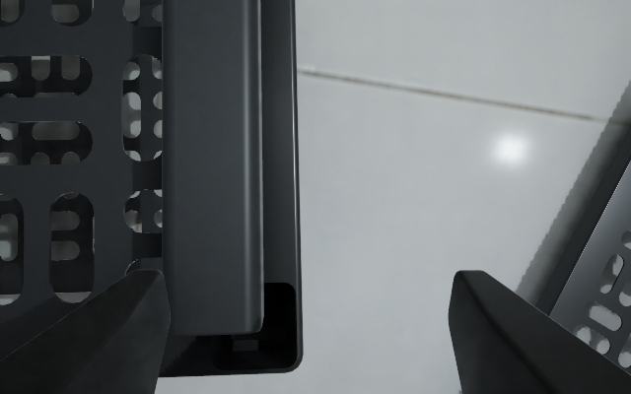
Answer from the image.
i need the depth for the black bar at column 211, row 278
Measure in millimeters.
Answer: 107 mm.
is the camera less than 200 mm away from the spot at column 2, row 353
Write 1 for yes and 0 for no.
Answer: 1
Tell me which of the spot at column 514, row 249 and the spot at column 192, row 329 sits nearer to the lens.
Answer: The spot at column 192, row 329.
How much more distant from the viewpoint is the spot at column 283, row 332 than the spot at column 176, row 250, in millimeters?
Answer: 50 mm.
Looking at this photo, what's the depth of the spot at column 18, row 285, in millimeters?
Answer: 297 mm.
